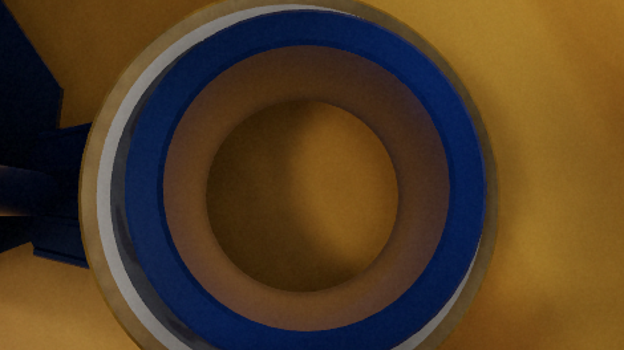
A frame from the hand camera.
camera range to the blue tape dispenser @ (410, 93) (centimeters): 11
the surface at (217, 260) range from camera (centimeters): 14
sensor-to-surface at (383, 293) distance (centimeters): 12
